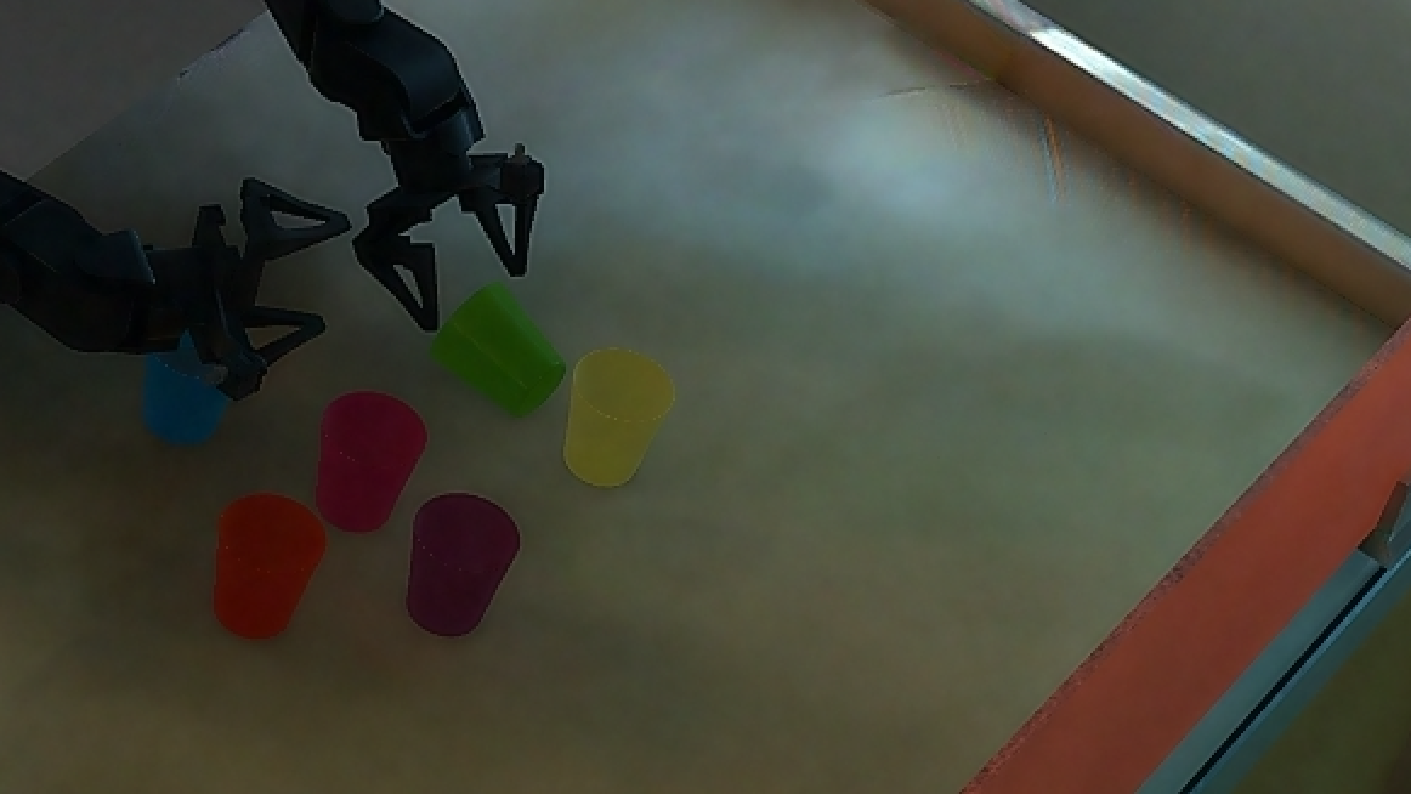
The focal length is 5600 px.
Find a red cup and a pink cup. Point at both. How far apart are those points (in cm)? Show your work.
Red cup: at (292, 547), depth ≈ 405.0 cm
Pink cup: at (360, 455), depth ≈ 417.0 cm
Offset across the image ≈ 6.7 cm
Depth offset = 417.0 - 405.0 = 12.0 cm
Straight-line distance = √(offset across the image² + depth offset²) = √(6.7² + 12.0²) = 13.7 cm
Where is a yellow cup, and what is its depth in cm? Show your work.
Pixel: (610, 421)
Opposite edges: (611, 485), (628, 349)
Apparent size = √((628 - 611)² + (485 - 349)²) = 137 px
Actual size ≈ 10.3 cm
Depth = focal length · actual size / apparent size = 5600 · 10.3 / 137 = 421.0 cm
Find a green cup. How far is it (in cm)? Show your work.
Pixel: (525, 360)
Opposite edges: (456, 310), (546, 400)
Apparent size = √((546 - 456)² + (400 - 310)²) = 127 px
Actual size ≈ 10.2 cm
Depth = focal length · actual size / apparent size = 5600 · 10.2 / 127 = 449.8 cm
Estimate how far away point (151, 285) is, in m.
3.942
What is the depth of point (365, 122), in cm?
421.5
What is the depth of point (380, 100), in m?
4.196
